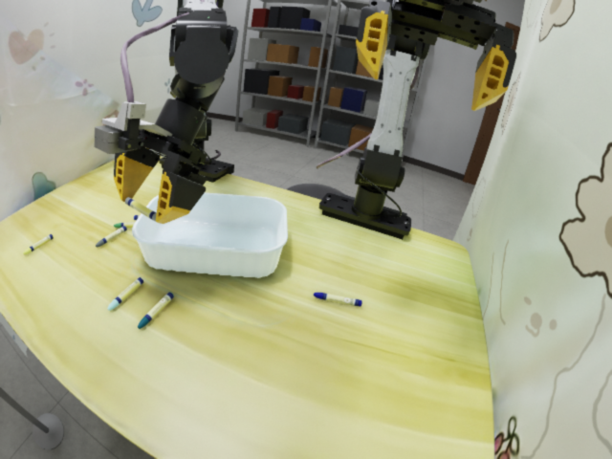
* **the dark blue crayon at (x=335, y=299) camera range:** 42.2 centimeters
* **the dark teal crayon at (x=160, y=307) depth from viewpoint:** 35.7 centimeters
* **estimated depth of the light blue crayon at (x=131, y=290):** 37.0 centimeters
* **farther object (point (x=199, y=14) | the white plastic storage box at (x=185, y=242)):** the white plastic storage box at (x=185, y=242)
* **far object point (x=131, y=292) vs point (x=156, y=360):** point (x=131, y=292)
